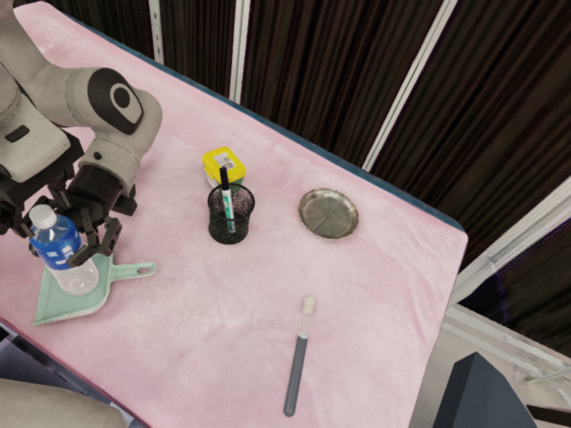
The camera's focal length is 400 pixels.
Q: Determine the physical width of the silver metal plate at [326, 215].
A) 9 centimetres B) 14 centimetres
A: B)
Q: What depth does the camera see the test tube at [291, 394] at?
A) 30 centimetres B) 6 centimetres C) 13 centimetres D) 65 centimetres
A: D)
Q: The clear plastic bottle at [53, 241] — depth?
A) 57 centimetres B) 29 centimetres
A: A)
